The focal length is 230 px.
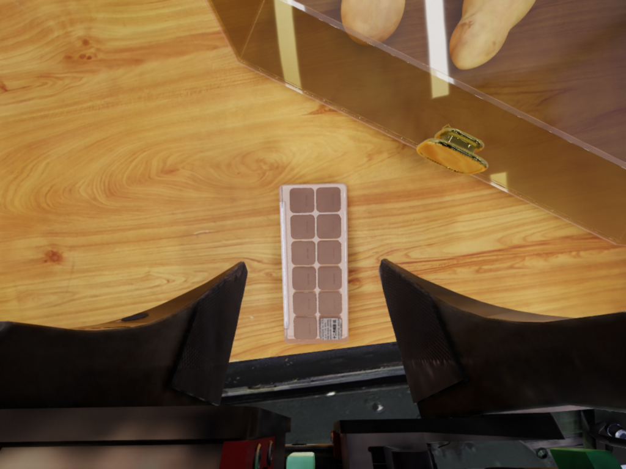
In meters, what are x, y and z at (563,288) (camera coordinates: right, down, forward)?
(0.210, 0.045, 0.195)

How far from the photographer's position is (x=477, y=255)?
193 mm

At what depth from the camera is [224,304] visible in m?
0.11

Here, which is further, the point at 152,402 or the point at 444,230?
the point at 444,230

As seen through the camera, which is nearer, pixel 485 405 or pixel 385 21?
pixel 485 405

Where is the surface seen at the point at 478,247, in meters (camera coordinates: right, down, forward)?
(0.138, 0.010, 0.193)

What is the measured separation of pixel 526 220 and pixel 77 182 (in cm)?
37.2

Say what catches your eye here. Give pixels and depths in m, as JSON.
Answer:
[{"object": "brown eyeshadow palette", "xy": [307, 221], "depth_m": 0.181}]

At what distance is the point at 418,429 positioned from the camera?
0.06 metres

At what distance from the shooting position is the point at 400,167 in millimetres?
188

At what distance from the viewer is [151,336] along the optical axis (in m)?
0.07

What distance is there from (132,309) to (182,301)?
6.40 inches

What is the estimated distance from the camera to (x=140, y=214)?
19.5cm

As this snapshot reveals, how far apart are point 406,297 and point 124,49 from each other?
27.1 cm

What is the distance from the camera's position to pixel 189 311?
0.278 feet

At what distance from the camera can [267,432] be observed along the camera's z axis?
0.115 ft

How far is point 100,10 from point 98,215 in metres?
0.16

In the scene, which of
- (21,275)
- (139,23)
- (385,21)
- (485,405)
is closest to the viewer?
(485,405)
